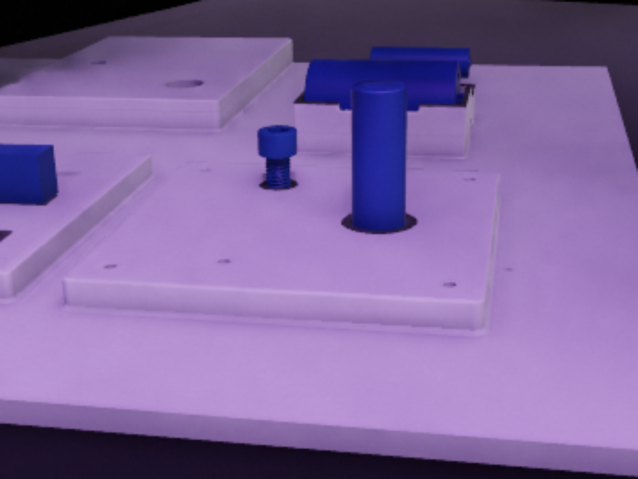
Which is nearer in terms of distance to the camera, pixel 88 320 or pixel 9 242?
pixel 88 320

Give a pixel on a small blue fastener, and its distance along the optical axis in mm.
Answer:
(276, 140), 343 mm

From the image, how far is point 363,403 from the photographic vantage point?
9.23 inches

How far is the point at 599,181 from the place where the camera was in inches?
14.95

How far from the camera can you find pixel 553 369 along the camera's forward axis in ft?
0.812

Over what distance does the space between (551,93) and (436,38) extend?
0.639 feet

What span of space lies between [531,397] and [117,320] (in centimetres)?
10.7

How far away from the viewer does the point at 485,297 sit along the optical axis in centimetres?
26.6

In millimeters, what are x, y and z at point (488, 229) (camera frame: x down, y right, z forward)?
(-3, 48, 310)

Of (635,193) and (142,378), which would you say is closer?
(142,378)

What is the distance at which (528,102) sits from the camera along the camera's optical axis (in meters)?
0.493

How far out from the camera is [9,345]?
10.42 inches

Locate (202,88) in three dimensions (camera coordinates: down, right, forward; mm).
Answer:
(-66, -51, 472)

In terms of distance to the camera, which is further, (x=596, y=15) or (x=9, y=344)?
(x=596, y=15)

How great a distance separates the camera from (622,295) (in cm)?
28.6

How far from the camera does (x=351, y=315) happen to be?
0.885 ft

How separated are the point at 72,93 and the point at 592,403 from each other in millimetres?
304

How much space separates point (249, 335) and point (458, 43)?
0.442m
